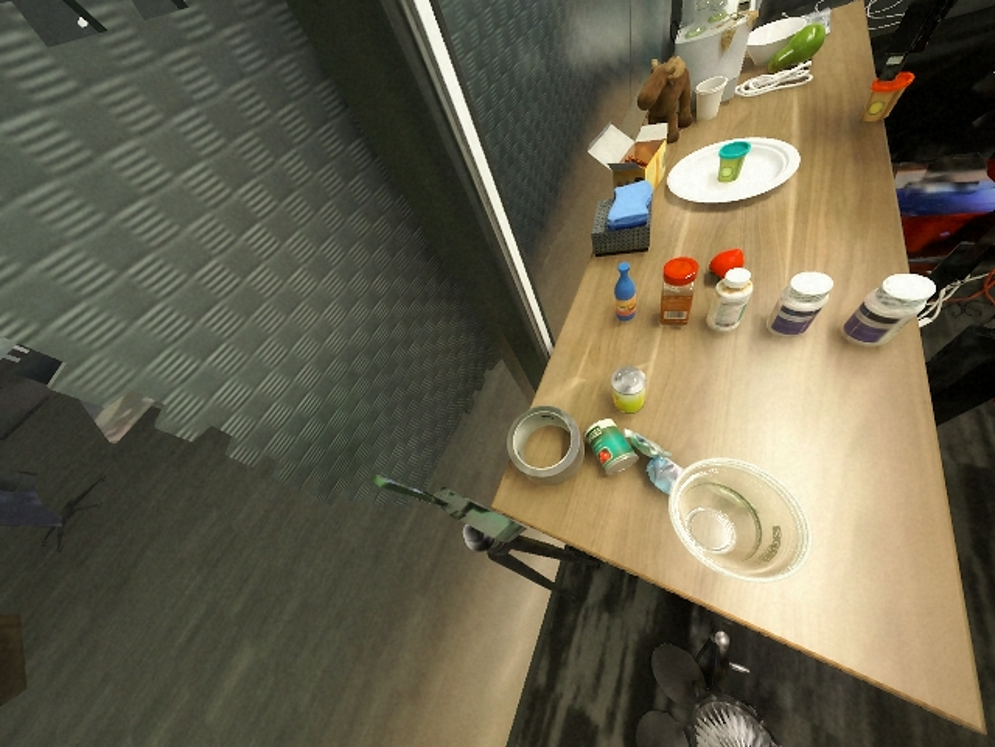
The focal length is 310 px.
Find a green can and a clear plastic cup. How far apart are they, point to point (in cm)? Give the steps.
Green can: pixel (613, 461), depth ≈ 39.0 cm
Clear plastic cup: pixel (745, 498), depth ≈ 30.0 cm
Offset in the image plane ≈ 9.6 cm
Depth offset = 39.0 − 30.0 = 9.0 cm
Total distance = √(offset in the image plane² + depth offset²) = √(9.6² + 9.0²) = 13.2 cm
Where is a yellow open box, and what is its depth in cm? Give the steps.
Position in the image: (613, 140)
Edge pixels: (589, 153), (665, 157)
Size in the image = √((665 − 589)² + (157 − 153)²) = 76 px
Actual size ≈ 16.6 cm
Distance from the camera = focal length × actual size / size in the image = 310 × 16.6 / 76 = 67.7 cm
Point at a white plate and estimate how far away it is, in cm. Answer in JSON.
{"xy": [764, 171], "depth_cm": 61.3}
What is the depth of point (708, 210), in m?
0.614
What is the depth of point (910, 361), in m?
0.372
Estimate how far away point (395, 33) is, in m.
0.229
